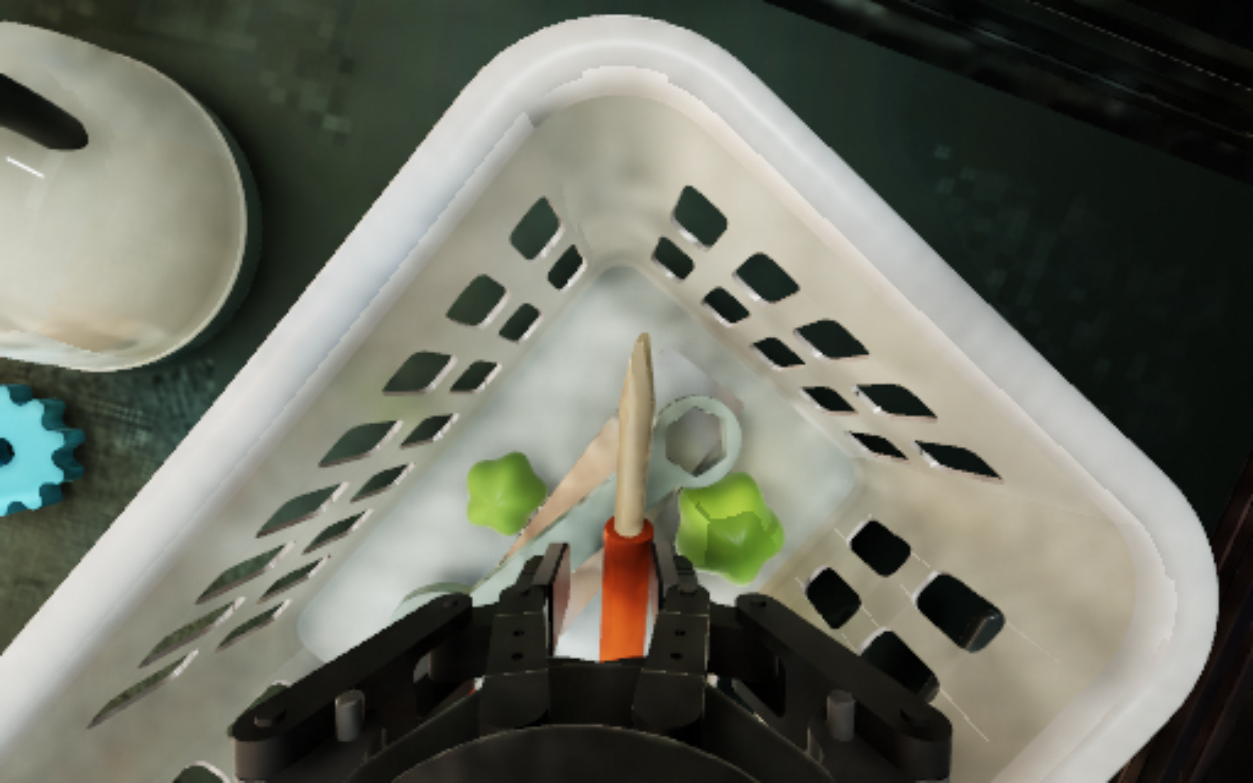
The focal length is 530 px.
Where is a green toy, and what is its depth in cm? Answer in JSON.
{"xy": [720, 534], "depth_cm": 19.7}
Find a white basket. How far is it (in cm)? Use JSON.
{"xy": [1063, 659], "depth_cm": 12.5}
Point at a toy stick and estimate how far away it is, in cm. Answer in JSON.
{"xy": [625, 571], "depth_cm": 19.3}
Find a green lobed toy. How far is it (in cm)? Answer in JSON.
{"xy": [502, 497], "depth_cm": 20.2}
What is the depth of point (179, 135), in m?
0.187
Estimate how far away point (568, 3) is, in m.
0.215
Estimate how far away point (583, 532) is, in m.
0.208
